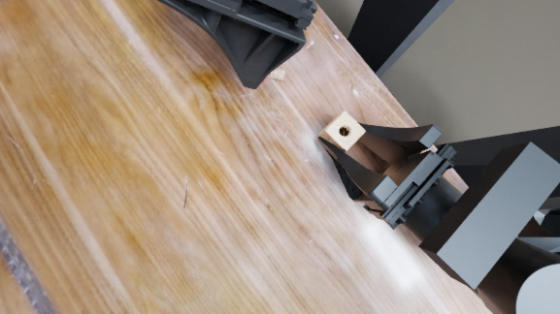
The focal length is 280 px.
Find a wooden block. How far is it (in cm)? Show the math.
Pixel: (334, 132)
Edge pixels: (329, 123), (352, 145)
Size in the image = √((352 − 329)² + (145 − 123)²) = 32 px
Actual size ≈ 3.1 cm
Depth = focal length × actual size / size in the image = 280 × 3.1 / 32 = 27.1 cm
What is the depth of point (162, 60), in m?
0.36
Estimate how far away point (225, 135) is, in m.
0.34
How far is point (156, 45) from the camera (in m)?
0.36
